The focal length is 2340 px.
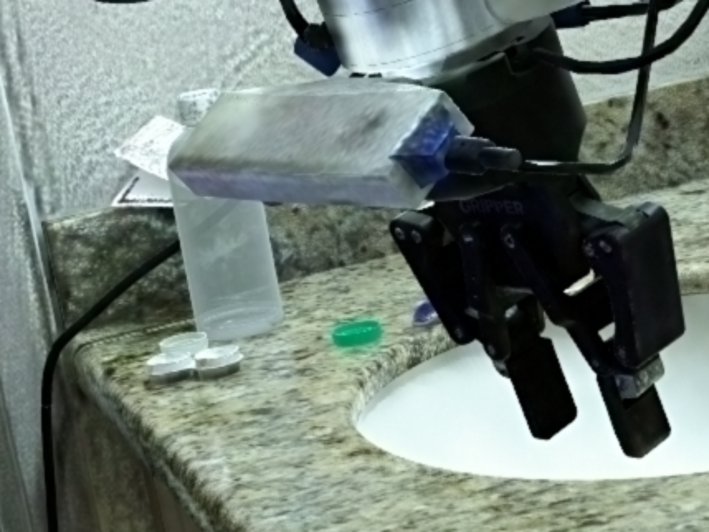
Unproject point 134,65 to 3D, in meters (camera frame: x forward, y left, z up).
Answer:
(1.639, 0.154, 0.140)

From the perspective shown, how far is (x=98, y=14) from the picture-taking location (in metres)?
1.627

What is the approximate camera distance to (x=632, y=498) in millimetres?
1055

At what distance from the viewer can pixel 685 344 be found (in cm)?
149.4

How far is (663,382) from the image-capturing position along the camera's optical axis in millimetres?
1494

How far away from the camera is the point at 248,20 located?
5.434 ft

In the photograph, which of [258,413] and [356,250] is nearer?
[258,413]

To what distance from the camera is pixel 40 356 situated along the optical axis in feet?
5.372

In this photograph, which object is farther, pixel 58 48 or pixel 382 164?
pixel 58 48

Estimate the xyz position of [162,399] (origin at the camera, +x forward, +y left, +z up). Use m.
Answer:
(1.400, 0.115, -0.080)

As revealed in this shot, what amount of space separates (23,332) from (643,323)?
843mm

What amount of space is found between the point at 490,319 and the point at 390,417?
47.9 cm

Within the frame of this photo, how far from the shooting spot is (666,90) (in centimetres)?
173.0

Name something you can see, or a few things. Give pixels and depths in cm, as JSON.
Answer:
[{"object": "power cord", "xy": [55, 349], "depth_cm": 157.6}]

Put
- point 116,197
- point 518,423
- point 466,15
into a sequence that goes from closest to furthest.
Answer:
point 466,15
point 518,423
point 116,197

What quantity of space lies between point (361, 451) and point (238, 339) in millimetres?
321

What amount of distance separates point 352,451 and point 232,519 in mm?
94

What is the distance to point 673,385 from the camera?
1.493 m
